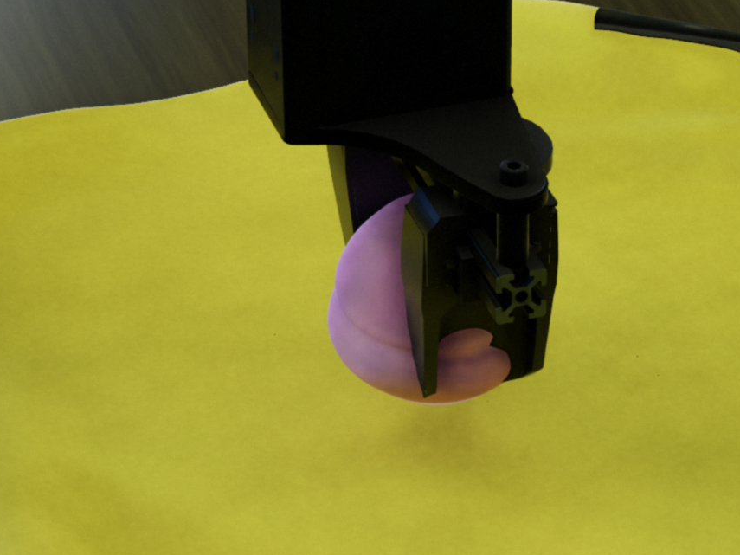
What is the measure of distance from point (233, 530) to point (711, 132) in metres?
0.179

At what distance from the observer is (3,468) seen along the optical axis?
735mm

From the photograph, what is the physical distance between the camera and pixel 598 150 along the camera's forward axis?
0.842m

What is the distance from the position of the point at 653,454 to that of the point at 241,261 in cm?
11.5

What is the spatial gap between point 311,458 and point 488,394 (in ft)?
0.143

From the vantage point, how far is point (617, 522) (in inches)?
28.53

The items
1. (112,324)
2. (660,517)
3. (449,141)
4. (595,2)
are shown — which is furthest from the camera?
(595,2)

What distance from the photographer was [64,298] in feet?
2.608

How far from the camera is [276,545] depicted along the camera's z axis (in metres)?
0.719

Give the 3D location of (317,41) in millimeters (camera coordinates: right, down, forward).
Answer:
(-10, -44, 676)

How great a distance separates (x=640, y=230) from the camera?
0.817 metres

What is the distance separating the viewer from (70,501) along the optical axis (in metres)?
0.728

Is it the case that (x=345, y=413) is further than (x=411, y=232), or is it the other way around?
(x=345, y=413)

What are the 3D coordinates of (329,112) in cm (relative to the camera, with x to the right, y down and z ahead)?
(-0.8, -3.1, 68.5)

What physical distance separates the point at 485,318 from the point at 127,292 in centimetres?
11.2

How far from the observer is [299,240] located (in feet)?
2.671

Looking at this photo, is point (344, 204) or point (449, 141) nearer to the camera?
point (449, 141)

